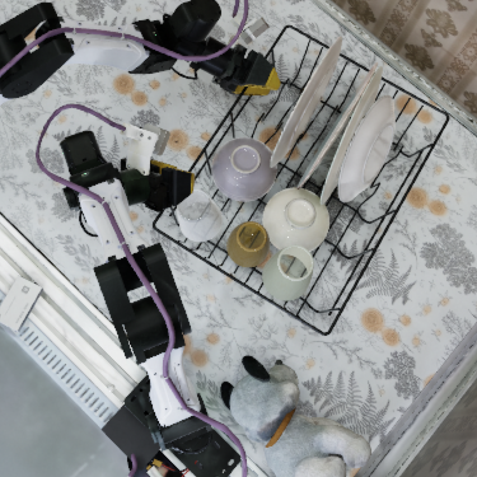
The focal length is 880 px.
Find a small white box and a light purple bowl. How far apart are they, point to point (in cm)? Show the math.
Small white box: at (15, 309), depth: about 145.8 cm
Light purple bowl: at (243, 159), depth: about 150.1 cm
Gap in the image plane: about 45.4 cm
Depth gap = 150.1 - 145.8 = 4.3 cm
Distance = sqrt(gap in the image plane^2 + depth gap^2) = sqrt(45.4^2 + 4.3^2) = 45.6 cm
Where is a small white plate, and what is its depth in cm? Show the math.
Pixel: (368, 164)
Edge pixels: (342, 202), (393, 100)
Apparent span = sqrt((393 - 342)^2 + (202 - 100)^2) = 114 px
Actual span: about 19.5 cm
Depth = focal length * actual span / apparent span = 880 * 19.5 / 114 = 150.5 cm
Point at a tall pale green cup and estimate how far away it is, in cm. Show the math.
Pixel: (288, 277)
Edge pixels: (272, 255), (306, 289)
Apparent span = sqrt((306 - 272)^2 + (289 - 255)^2) = 48 px
Actual span: about 7.7 cm
Depth = focal length * actual span / apparent span = 880 * 7.7 / 48 = 141.2 cm
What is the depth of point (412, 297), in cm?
151.8
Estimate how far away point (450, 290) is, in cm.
152.5
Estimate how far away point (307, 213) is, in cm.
147.2
